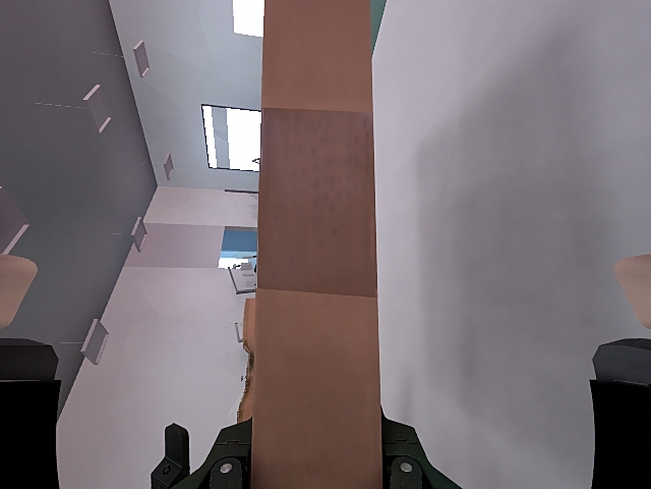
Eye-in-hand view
deeper object, pixel (607,224) vs the small brown cardboard box seen at (330,132)	pixel (607,224)
depth reading for pixel (497,257) (mm)	226
pixel (328,292) depth (mm)	121
distance between the small brown cardboard box seen at (330,132) and pixel (328,292) (mm)	67
pixel (505,124)-to-pixel (416,304) depth gap (mm)	119
